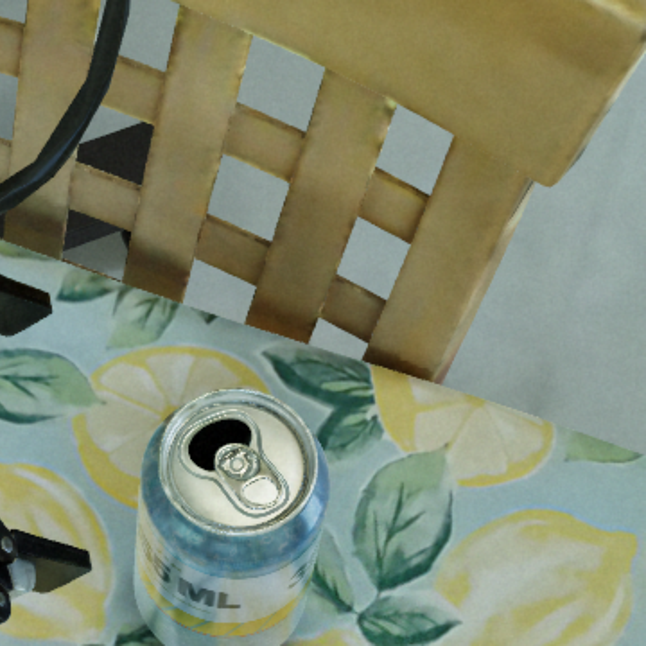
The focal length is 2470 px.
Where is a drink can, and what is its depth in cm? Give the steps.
Position in the image: (223, 481)
Edges: (138, 512), (324, 523)
Size in the image = sqrt((324 - 138)^2 + (523 - 512)^2) = 186 px
Actual size ≈ 6.4 cm
Distance = focal length * actual size / size in the image = 2470 * 6.4 / 186 = 85.0 cm
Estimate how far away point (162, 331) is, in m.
0.988
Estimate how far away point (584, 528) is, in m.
0.949
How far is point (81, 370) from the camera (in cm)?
98.1
